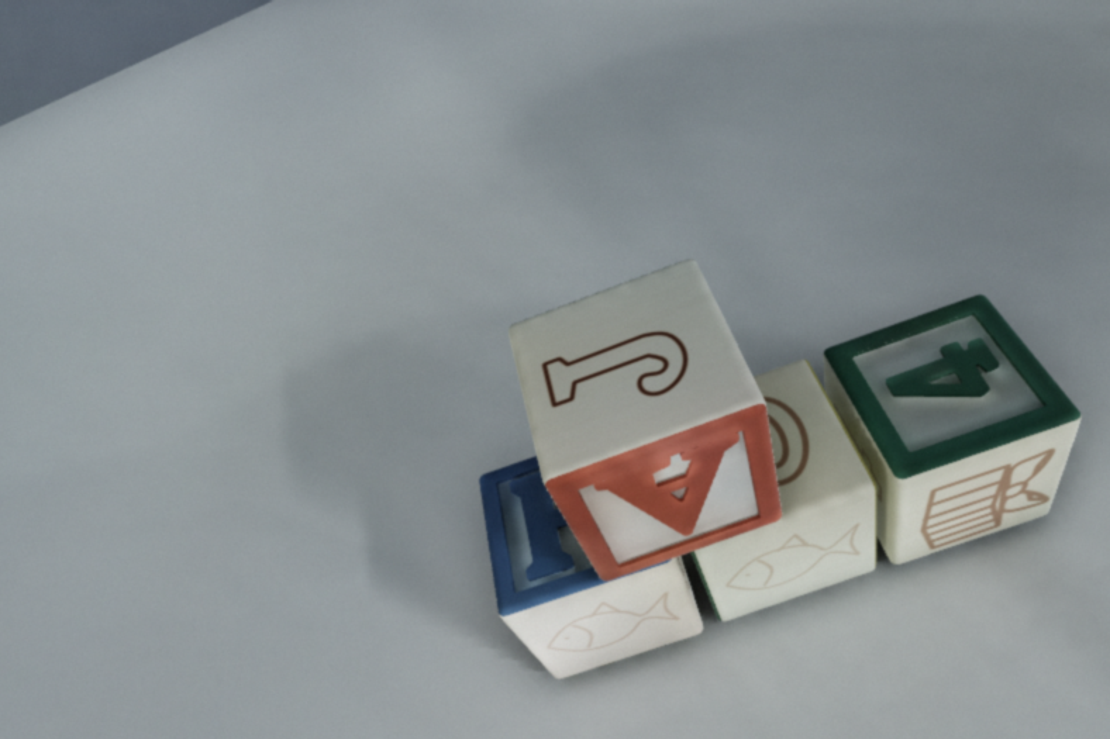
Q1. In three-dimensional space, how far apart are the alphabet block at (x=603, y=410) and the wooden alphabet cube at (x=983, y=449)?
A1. Roughly 61 millimeters

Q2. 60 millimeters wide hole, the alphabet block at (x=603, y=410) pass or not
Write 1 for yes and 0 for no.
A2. 1

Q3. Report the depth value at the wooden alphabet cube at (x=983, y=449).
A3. Roughly 121 millimeters

